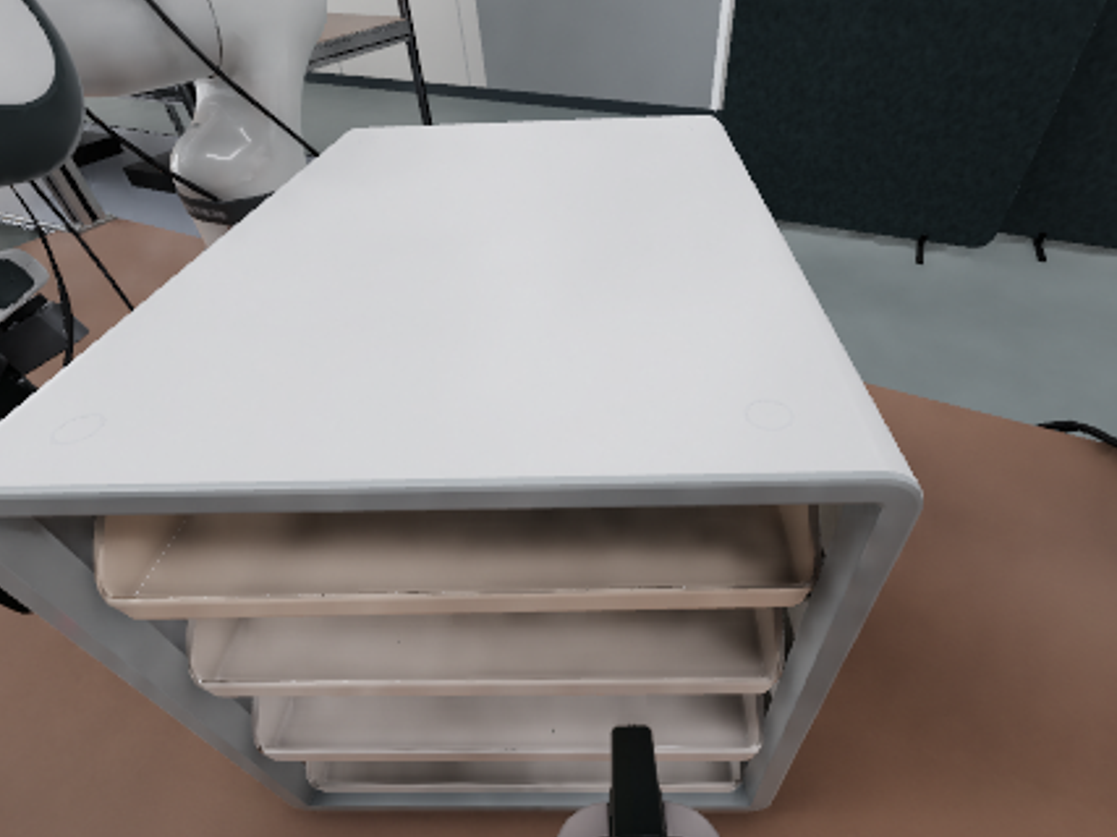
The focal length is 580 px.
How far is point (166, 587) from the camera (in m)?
0.221
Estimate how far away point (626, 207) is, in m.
0.287
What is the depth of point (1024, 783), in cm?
36.4
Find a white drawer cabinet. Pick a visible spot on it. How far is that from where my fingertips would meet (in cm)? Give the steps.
Where the fingertips would meet: at (630, 756), depth ≈ 15.6 cm
White drawer cabinet: at (446, 448), depth ≈ 16.4 cm
Ahead = object depth - fingertip depth = 16.4 - 15.6 = 0.8 cm
Right of the fingertips ≈ -5.2 cm
Down from the fingertips ≈ -8.2 cm
Total distance = √(ahead² + right² + down²) = √(0.8² + (-5.2)² + (-8.2)²) = 9.7 cm
